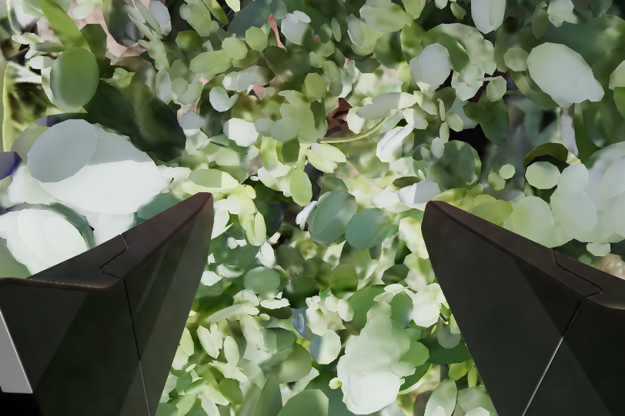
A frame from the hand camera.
[request] How far apart are the fingertips and the small leafy weed located at (x=285, y=174)? Measure in mm.
[reply] Close to 22 millimeters.
[request] How far must the end effector travel sideways and vertically to aim directly at the spot at pixel (x=426, y=116)? Measure in mm.
[reply] The move is 38 millimeters to the right and 23 millimeters up.
[request] Work out how far left or right the spot at pixel (x=247, y=297) is from the claw. Measure in mm.
[reply] Probably 24 millimeters to the left.
[request] State the up/down offset of the spot at pixel (x=247, y=297) from the gripper's pointing line in the end effector's frame. Measure in mm.
[reply] Move 45 millimeters down.
[request] how far is the spot at pixel (x=426, y=116) in front of gripper along the direction its pointing
Measure in mm.
[reply] That'd be 27 millimeters.
